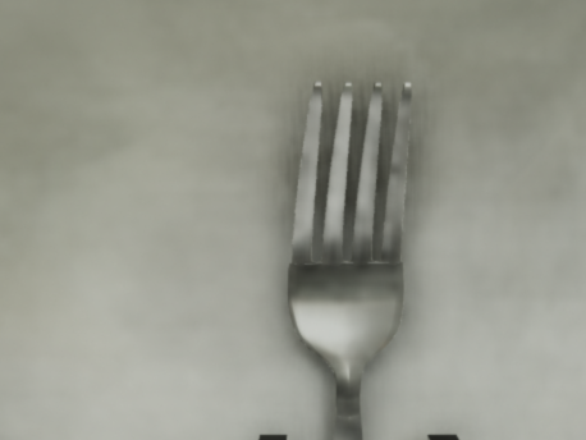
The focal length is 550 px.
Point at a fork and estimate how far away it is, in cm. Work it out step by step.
Position in the image: (339, 324)
Edge pixels: (293, 325), (397, 329)
Size in pixels = √((397 - 293)² + (329 - 325)²) = 104 px
Physical size ≈ 2.6 cm
Distance = focal length · physical size / size in pixels = 550 · 2.6 / 104 = 13.8 cm
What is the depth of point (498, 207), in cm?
13.7
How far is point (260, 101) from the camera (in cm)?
12.6
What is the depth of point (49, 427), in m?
0.139
